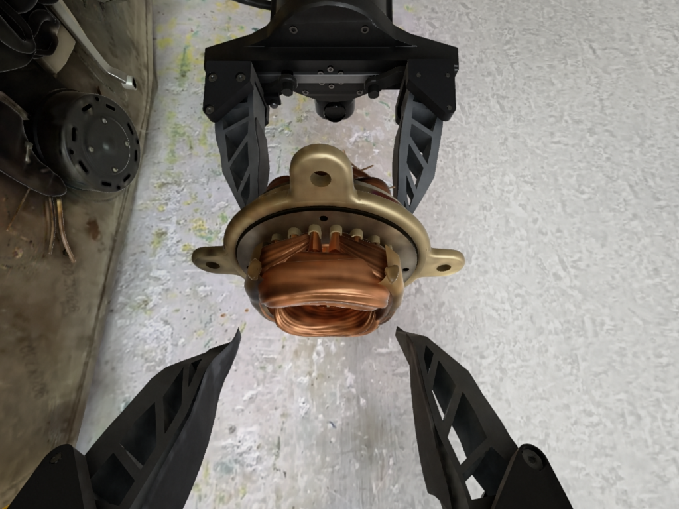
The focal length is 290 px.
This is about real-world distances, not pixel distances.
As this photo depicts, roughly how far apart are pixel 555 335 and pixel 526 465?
1.104ft

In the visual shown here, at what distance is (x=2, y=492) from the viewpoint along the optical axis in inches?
8.47

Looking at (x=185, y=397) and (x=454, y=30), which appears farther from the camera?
(x=454, y=30)

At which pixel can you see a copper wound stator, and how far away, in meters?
[346,228], 0.120 meters

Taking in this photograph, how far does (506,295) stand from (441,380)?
0.29 meters

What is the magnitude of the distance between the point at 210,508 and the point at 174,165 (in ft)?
1.32

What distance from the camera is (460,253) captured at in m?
0.14

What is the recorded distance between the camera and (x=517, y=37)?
1.465 ft

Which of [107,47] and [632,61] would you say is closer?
[107,47]

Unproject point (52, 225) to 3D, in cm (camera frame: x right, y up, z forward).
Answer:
(-25.6, 2.6, 25.6)

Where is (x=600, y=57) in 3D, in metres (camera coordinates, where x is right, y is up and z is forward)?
(0.398, 0.301, 0.437)

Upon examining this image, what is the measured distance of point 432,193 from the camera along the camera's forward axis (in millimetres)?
381

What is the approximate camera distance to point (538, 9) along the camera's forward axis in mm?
460

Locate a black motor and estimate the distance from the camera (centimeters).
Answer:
(73,148), 24.9 centimeters

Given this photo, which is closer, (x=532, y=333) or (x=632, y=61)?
(x=532, y=333)

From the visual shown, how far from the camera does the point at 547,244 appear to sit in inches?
14.42

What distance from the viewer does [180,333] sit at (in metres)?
0.33

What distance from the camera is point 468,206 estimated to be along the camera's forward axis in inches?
14.86

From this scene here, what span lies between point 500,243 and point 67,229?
476 millimetres
